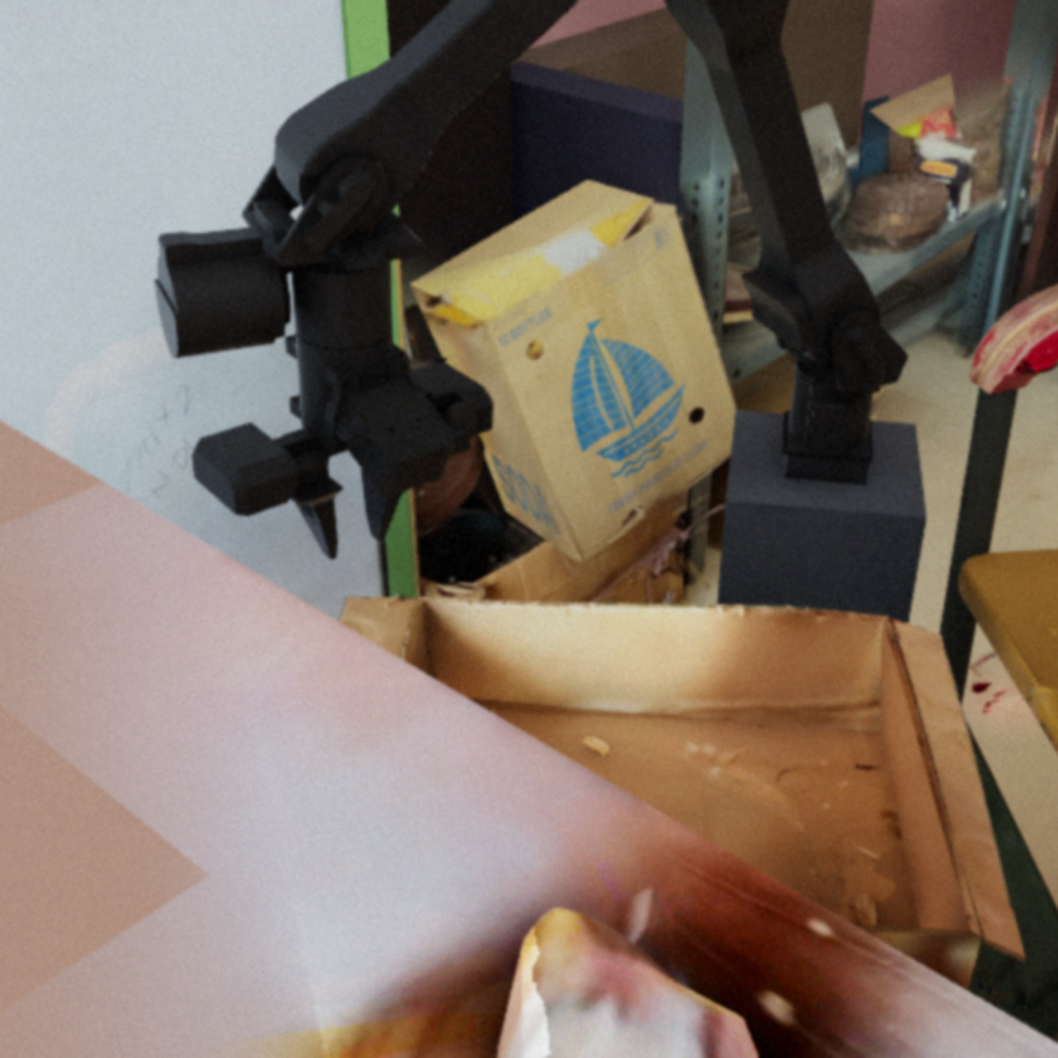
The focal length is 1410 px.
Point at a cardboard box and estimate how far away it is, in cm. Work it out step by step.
Position in the image: (555, 333)
Edges: (529, 213), (655, 512)
Apparent size = √((655 − 529)² + (512 − 213)²) = 324 px
Physical size ≈ 31.8 cm
Distance = focal length × physical size ÷ apparent size = 1410 × 31.8 ÷ 324 = 138.4 cm
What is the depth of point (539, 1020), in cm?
25.5
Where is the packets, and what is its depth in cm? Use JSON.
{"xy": [930, 136], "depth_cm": 215.4}
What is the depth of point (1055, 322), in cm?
83.4
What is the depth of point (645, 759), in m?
0.763
